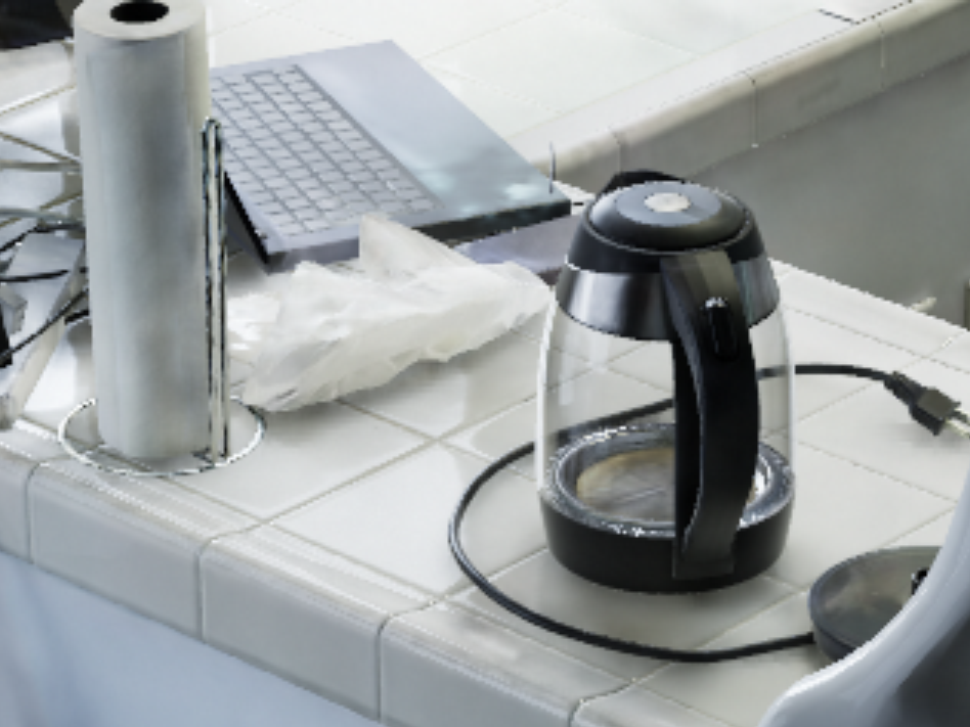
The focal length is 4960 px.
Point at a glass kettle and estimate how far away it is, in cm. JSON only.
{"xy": [686, 470], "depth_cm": 294.4}
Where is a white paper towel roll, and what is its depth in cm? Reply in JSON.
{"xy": [139, 292], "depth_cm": 308.7}
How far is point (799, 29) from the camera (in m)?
3.82
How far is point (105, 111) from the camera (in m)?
3.04
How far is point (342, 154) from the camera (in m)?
3.54
